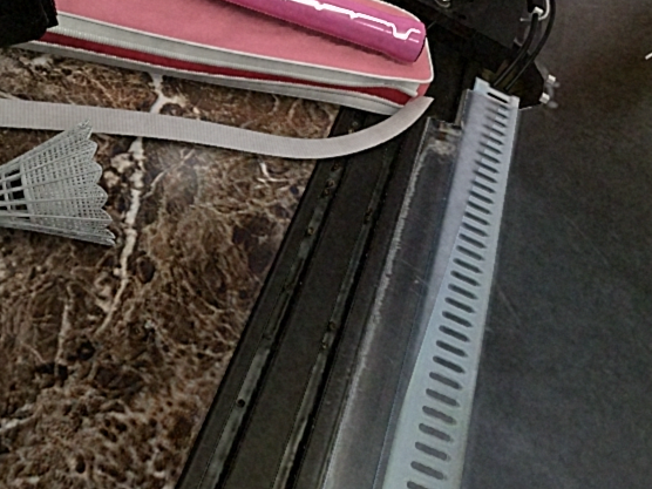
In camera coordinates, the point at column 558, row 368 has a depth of forty-five centimetres.
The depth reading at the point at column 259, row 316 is forty-one centimetres.
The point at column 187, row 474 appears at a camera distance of thirty-four centimetres.
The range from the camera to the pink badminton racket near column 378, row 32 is fifty-one centimetres.
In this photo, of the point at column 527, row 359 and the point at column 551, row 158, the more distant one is the point at column 551, row 158.
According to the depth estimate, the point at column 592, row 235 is fifty-four centimetres from the camera.
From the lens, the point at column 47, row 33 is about forty-eight centimetres away.
